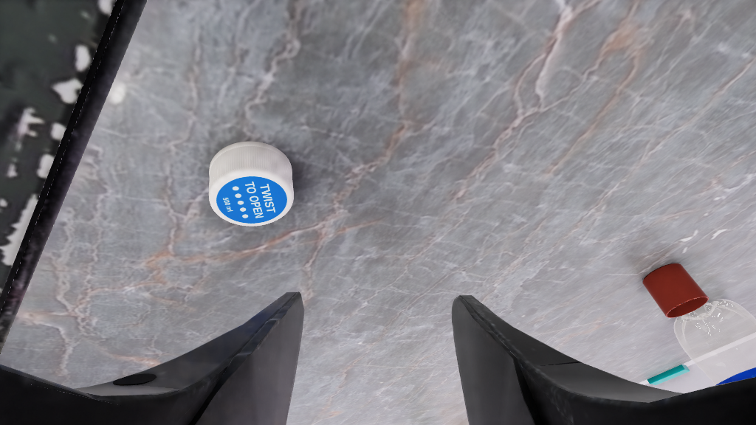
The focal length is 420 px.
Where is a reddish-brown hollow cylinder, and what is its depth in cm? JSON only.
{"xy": [673, 297], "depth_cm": 29.9}
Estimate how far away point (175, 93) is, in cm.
13.4
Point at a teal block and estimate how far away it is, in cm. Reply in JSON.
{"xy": [668, 374], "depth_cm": 57.8}
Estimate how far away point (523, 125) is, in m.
0.176
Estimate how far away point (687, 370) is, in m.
0.577
